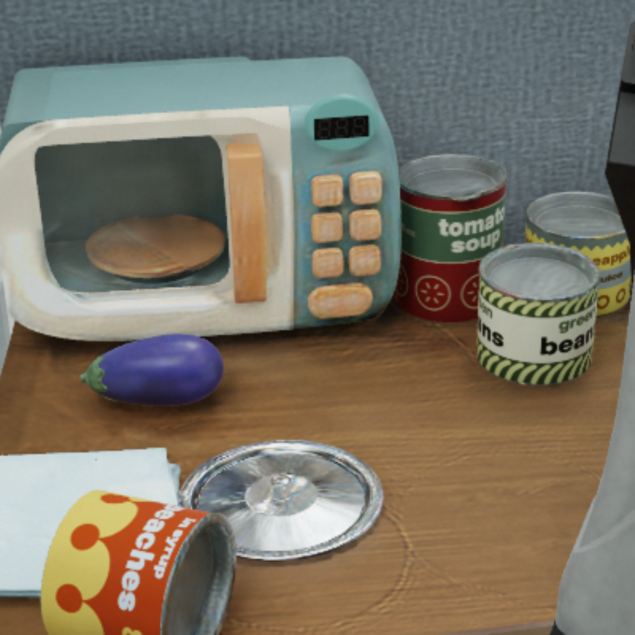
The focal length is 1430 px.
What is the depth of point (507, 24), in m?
0.901
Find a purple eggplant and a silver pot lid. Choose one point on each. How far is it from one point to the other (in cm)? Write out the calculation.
Purple eggplant: at (148, 375), depth ≈ 75.6 cm
Silver pot lid: at (251, 488), depth ≈ 70.6 cm
Offset across the image ≈ 8.0 cm
Depth offset = 75.6 − 70.6 = 5.0 cm
Total distance = √(offset across the image² + depth offset²) = √(8.0² + 5.0²) = 9.4 cm
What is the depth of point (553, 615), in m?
0.631
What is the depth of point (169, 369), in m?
0.755
